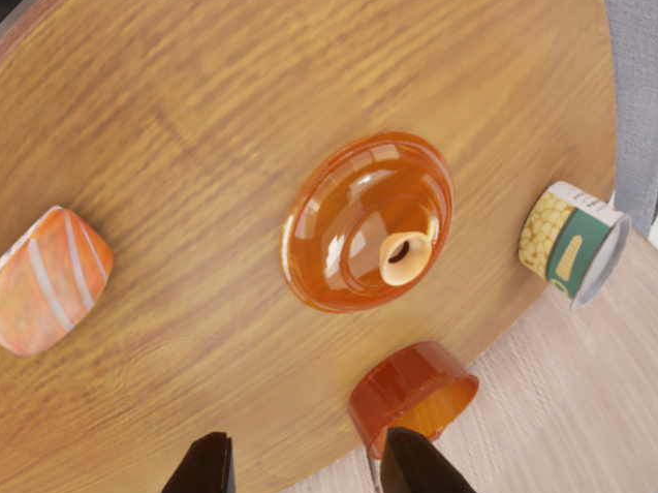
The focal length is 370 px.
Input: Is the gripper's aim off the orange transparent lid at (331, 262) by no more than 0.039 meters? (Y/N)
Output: N.
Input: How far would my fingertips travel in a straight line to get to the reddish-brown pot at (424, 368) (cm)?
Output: Around 11.1 centimeters to the reddish-brown pot at (424, 368).
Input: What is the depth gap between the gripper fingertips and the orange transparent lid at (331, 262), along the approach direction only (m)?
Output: About 0.034 meters along the axis.
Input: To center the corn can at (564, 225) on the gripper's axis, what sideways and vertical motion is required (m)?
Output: In the end effector's frame, pointing the fingers straight at the corn can at (564, 225) calls for a shift of 0.159 meters to the right and 0.070 meters up.
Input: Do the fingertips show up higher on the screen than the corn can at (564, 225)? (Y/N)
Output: N.
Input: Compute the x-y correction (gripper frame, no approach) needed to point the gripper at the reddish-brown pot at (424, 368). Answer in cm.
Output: Go 7.3 centimeters to the right and 1.2 centimeters down.
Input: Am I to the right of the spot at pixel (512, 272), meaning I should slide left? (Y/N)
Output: N.
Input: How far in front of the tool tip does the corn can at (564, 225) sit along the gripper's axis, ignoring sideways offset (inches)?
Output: About 2.9 inches.
